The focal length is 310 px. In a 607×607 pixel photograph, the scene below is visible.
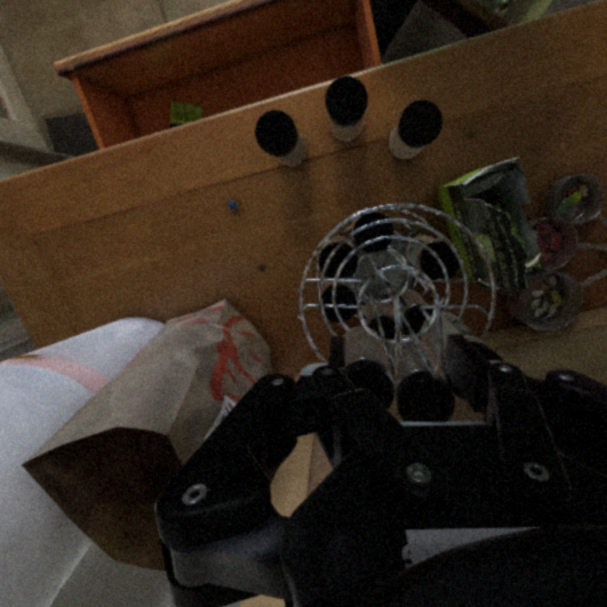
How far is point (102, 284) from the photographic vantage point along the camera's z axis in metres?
0.507

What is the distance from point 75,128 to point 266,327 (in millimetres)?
1397

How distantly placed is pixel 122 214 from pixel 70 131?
1.225 metres

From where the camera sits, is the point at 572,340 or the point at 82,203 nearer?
the point at 572,340

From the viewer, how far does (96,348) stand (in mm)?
396

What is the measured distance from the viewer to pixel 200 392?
0.294m

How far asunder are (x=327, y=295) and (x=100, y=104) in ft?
1.877

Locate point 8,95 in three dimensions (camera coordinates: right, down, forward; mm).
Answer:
(-1089, -799, 1256)

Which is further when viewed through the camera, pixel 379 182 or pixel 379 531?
pixel 379 182

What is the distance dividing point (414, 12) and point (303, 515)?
1.510 meters

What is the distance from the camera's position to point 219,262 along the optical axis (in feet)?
1.542

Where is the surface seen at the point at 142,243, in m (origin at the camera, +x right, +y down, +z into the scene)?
(-0.228, -0.093, 0.478)

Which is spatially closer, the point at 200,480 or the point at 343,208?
the point at 200,480

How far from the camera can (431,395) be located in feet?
0.766

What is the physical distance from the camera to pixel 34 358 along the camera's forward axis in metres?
0.354

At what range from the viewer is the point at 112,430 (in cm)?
30.0

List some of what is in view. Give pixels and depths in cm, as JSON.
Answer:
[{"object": "round container", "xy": [546, 320], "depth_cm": 41.5}, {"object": "silver spice rack", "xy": [378, 280], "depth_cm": 43.5}, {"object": "green box", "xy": [454, 196], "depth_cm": 34.2}]

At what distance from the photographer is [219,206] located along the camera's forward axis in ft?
1.460
